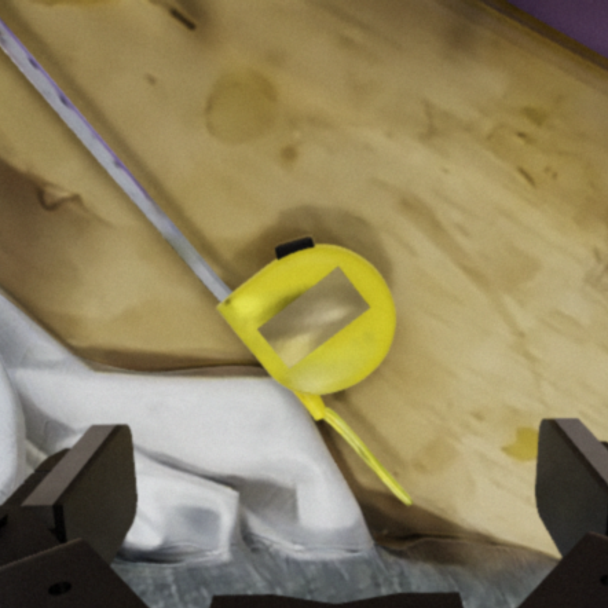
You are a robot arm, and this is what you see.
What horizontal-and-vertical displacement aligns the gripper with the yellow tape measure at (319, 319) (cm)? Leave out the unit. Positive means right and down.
-0.6, -0.1
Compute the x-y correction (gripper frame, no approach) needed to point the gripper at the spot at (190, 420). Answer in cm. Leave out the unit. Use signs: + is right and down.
-5.9, 4.3
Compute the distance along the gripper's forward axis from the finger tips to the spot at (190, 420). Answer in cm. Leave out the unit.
12.6
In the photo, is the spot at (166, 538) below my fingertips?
yes
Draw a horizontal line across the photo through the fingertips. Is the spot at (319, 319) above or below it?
above
